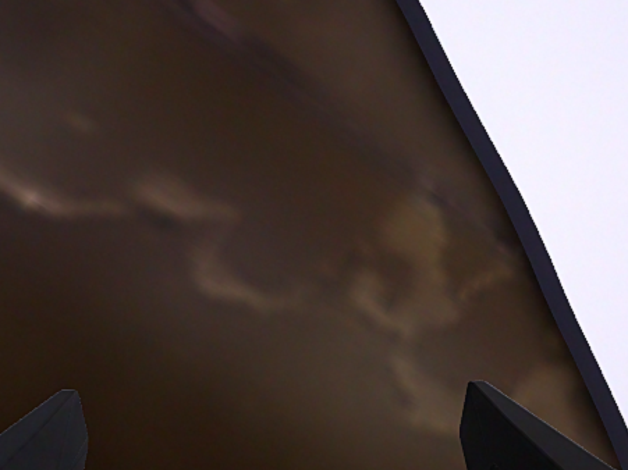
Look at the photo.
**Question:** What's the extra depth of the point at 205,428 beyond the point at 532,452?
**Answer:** 9.5 centimeters

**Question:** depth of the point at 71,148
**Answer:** 17.4 centimeters

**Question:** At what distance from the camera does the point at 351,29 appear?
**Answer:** 21.8 centimeters

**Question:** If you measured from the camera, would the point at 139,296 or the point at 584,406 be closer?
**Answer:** The point at 139,296

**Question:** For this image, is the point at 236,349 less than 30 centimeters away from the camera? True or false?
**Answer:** True

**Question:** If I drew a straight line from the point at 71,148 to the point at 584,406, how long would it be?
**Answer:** 21.5 centimeters

